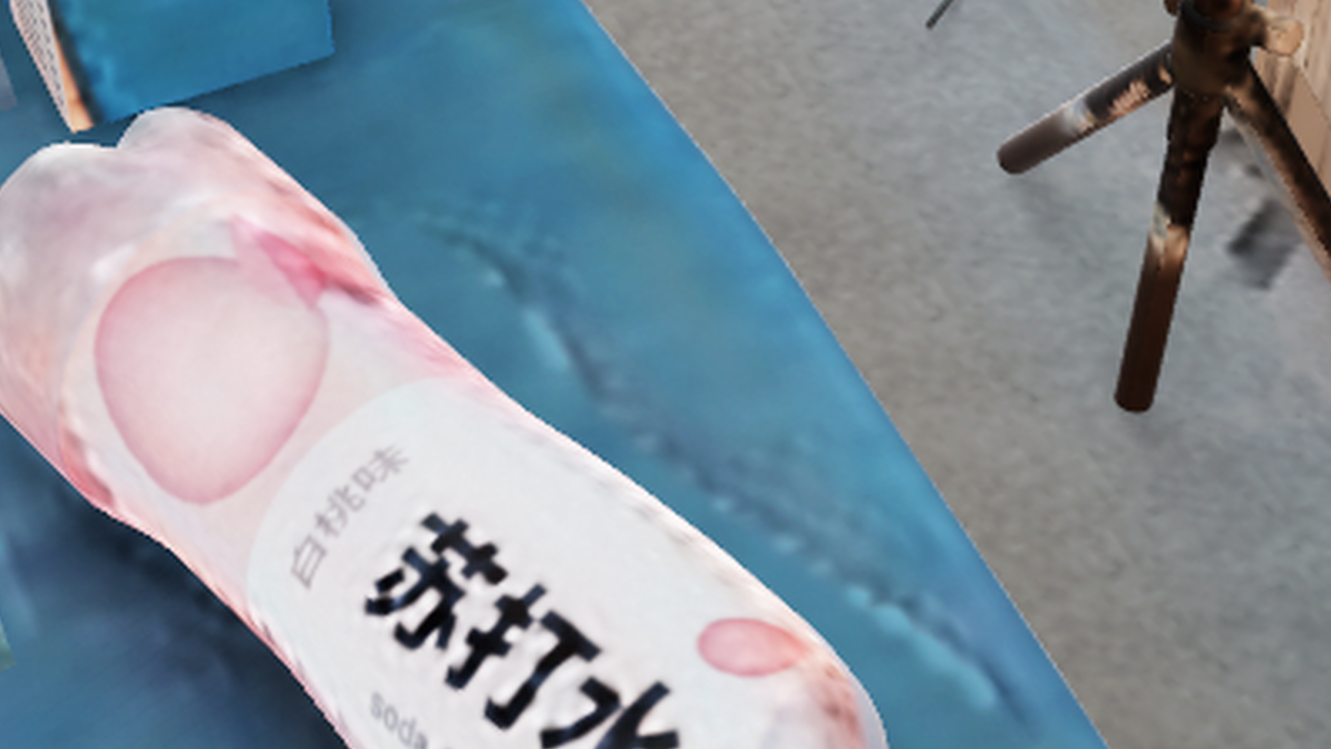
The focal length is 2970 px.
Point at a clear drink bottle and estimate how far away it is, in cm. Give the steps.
Location: (222, 319)
Edges: (308, 694), (564, 435)
Size in the image = √((564 - 308)² + (694 - 435)²) = 364 px
True size ≈ 5.6 cm
Depth = focal length × true size / size in the image = 2970 × 5.6 / 364 = 45.7 cm
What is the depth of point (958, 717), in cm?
49.5
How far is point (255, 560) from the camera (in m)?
0.46
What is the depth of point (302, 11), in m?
0.58
